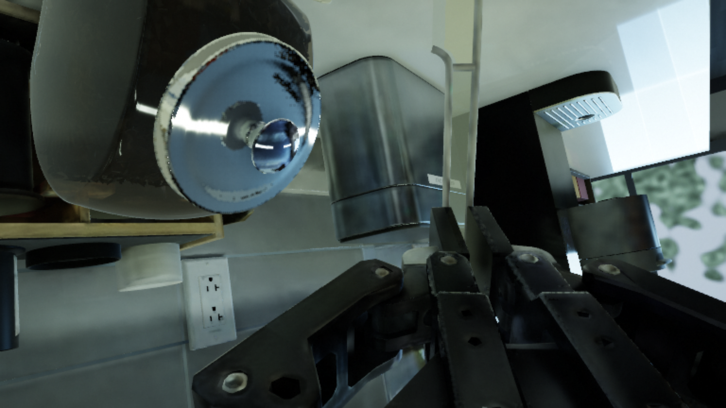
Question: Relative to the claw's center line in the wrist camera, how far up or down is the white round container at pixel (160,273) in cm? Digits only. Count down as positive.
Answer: 17.3

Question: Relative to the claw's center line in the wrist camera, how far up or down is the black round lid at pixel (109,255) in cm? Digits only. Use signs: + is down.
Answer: 13.1

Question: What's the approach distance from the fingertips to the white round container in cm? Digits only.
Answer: 26.5

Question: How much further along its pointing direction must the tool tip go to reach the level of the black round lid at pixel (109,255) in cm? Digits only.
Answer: 22.6

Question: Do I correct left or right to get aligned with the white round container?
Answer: left

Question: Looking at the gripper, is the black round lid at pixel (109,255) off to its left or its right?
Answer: left

